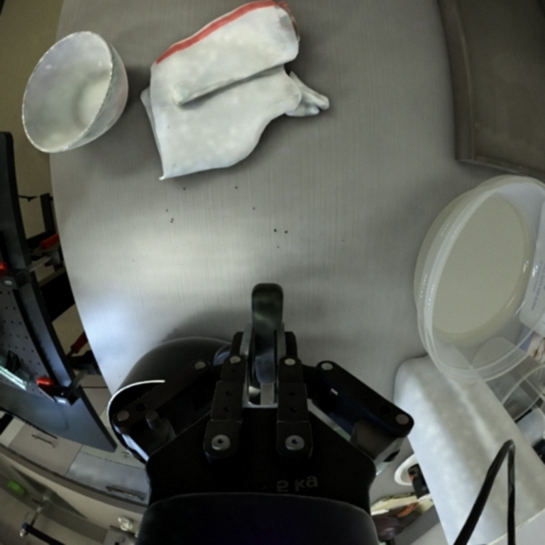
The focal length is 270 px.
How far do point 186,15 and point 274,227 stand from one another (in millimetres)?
279

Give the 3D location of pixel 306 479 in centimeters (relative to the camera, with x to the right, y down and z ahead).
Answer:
(1.2, 7.0, 7.4)

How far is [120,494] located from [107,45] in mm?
1309

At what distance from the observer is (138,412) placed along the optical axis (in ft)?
0.319

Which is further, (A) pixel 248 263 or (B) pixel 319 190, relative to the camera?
(A) pixel 248 263

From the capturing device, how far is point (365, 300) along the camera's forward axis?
1.059 ft

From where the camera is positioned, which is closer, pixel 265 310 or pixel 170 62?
pixel 265 310

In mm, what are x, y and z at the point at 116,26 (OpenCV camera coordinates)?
(-194, -306, 203)

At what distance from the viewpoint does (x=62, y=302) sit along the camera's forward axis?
0.427m

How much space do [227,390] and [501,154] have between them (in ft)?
1.309

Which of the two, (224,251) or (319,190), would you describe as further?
(224,251)

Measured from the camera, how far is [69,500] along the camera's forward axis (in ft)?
2.419

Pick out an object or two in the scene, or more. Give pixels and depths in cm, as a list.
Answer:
- white towel (189, 91): 20.9 cm
- white bowl (93, 88): 22.8 cm
- clear plastic round container (431, 250): 23.9 cm
- drawer (97, 468): 81.5 cm

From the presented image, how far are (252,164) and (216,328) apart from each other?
7.98 inches

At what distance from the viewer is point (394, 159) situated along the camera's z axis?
10.40 inches

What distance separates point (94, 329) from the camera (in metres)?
0.348

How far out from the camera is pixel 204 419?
0.326 ft

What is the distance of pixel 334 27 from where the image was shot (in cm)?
21.2
